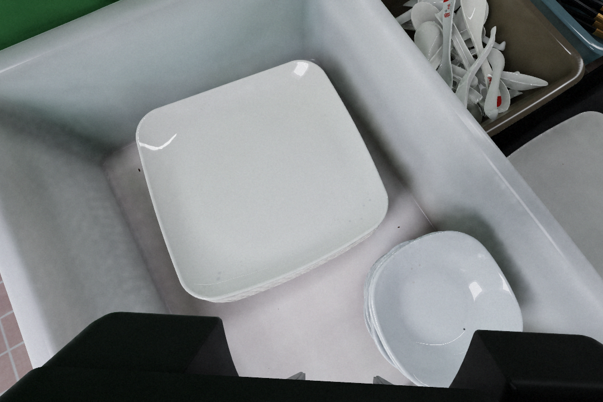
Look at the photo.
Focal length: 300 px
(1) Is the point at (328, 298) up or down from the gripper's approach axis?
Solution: down
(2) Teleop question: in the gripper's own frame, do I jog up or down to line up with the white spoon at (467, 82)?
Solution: up
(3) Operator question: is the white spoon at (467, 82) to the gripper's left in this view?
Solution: no
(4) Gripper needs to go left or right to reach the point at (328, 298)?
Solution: left
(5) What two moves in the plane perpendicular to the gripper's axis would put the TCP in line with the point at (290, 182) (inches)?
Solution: 2.5in to the left, 1.3in up
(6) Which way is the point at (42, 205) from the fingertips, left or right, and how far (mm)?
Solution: 277mm to the left
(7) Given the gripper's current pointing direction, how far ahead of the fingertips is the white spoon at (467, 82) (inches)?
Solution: ~10.9in
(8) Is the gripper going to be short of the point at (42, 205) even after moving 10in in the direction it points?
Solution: no
